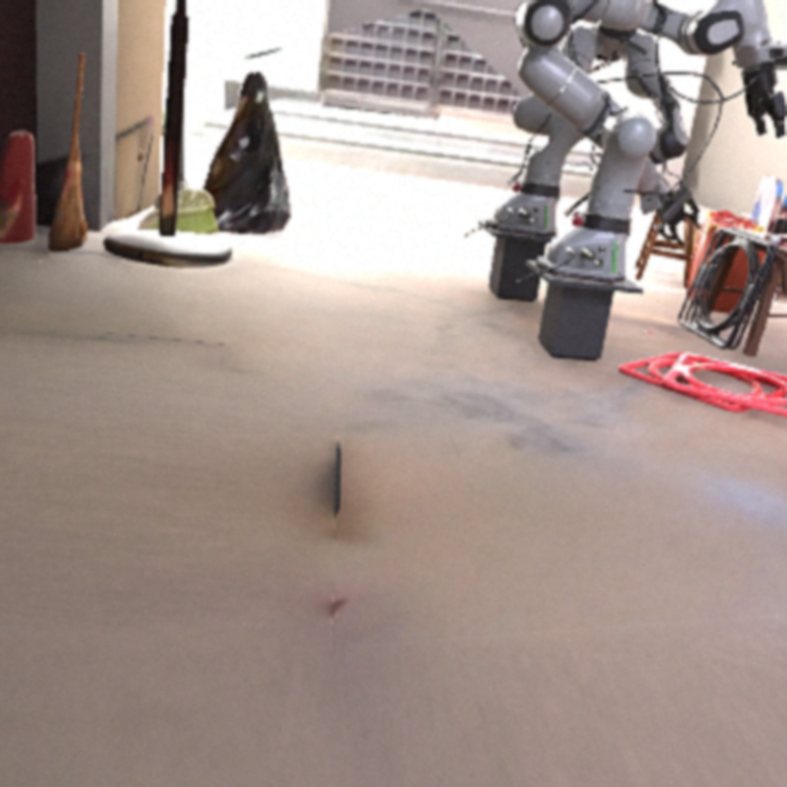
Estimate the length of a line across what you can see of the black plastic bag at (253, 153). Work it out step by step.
Actual size ≈ 26.9 cm
Edge pixels: (210, 162), (279, 148)
Size in the image = √((279 - 210)² + (162 - 148)²) = 70 px
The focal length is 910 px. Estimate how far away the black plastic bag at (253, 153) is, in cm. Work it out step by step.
Depth = focal length · actual size / size in the image = 910 · 26.9 / 70 = 349.7 cm
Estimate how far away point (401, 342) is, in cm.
221.0
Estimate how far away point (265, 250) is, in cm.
307.5
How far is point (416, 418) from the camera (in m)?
1.73
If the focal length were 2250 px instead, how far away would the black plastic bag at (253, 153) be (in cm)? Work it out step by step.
Depth = focal length · actual size / size in the image = 2250 · 26.9 / 70 = 864.6 cm
